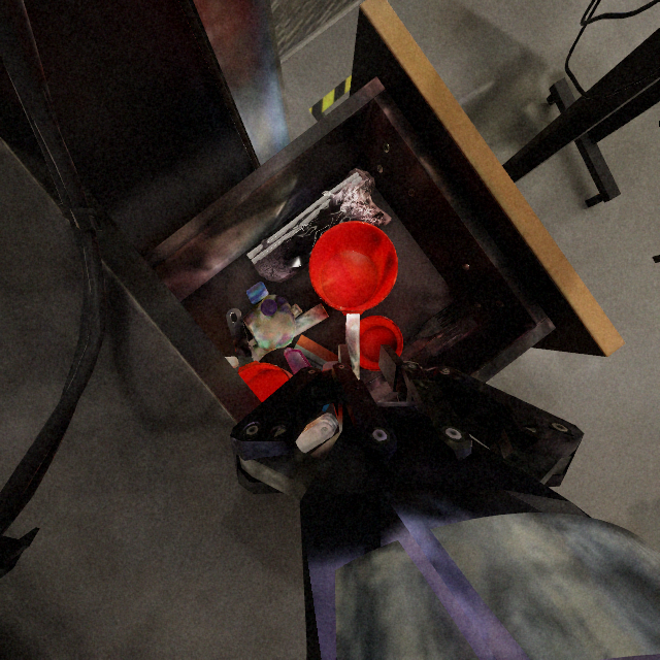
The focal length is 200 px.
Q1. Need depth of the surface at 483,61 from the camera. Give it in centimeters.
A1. 94.5 centimeters

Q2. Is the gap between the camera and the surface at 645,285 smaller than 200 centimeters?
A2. yes

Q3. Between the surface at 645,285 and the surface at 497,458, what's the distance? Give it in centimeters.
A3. 182.4 centimeters

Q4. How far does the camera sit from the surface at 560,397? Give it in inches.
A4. 39.9 inches

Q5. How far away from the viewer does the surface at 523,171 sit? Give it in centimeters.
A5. 57.2 centimeters

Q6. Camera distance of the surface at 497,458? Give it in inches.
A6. 2.8 inches

